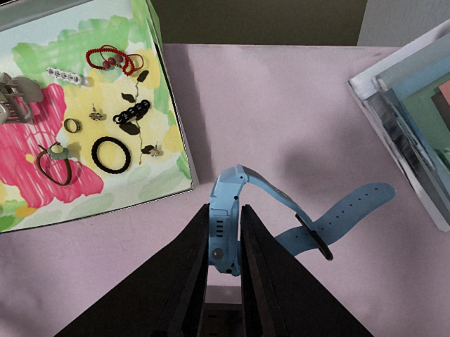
**Does the end effector have to travel left to line up with the red cord bracelet? Answer in JSON.**
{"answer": true}

**Report the distance the red cord bracelet lies ahead of the fingertips along the gripper's heading. I need it in centimeters. Roughly is fine. Answer in JSON.**
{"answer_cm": 17}

